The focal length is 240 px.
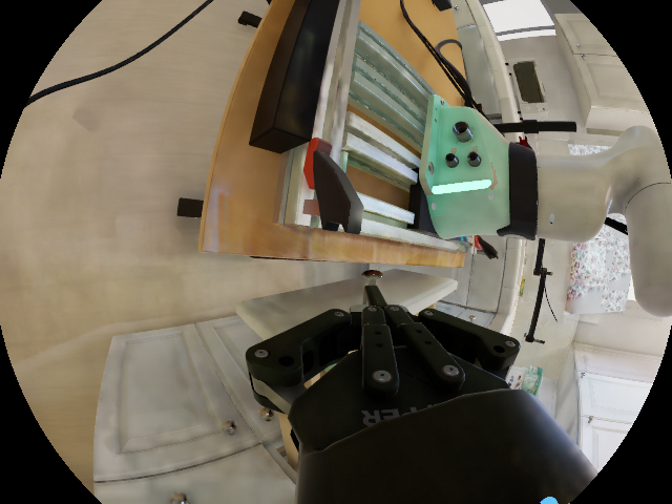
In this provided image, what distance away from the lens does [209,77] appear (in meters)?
0.73

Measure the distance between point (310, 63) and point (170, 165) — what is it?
869 millimetres

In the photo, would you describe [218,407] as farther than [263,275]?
No

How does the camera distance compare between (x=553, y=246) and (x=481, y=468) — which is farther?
(x=553, y=246)

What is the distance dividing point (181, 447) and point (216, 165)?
45.6cm

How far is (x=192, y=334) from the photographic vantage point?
0.67 meters

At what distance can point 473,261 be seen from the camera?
3.094ft

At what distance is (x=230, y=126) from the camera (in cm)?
15.8

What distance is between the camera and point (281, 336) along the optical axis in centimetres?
9.5

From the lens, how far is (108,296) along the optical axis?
0.59 metres

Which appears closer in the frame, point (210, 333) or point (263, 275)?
point (210, 333)

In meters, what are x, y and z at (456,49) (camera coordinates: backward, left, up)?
(-0.483, -0.379, 0.637)

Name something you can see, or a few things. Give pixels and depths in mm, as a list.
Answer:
- cabinet door (164, 403): 342 mm

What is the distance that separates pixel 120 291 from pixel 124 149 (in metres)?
0.54

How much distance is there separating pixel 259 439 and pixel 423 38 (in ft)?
2.55

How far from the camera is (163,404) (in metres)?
0.34

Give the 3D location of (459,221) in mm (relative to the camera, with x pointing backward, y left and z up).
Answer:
(-275, -159, 40)

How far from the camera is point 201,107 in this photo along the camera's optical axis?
29.51 inches
